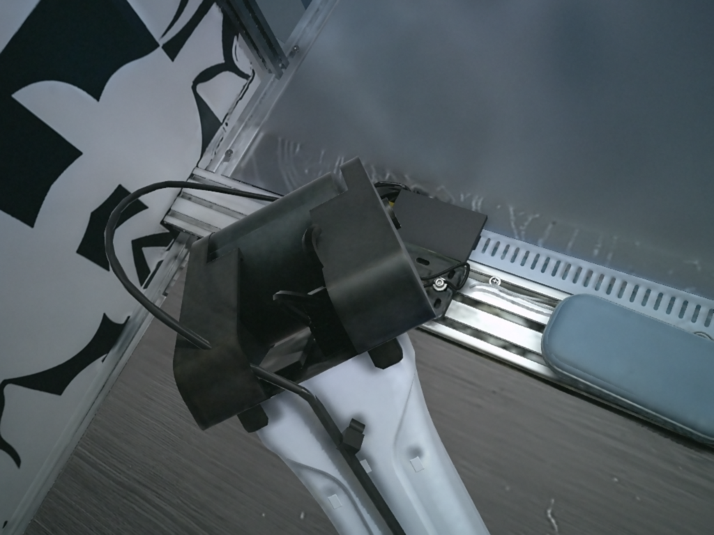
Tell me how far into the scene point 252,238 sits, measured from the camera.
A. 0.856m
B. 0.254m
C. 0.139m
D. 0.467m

B. 0.254m

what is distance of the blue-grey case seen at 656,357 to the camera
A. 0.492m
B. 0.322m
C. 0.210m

A. 0.492m

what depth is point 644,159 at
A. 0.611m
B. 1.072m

A. 0.611m

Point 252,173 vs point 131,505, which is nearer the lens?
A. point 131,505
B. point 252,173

A. point 131,505

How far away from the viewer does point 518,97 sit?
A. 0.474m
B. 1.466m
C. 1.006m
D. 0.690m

D. 0.690m

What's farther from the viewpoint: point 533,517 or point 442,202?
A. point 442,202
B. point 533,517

A. point 442,202

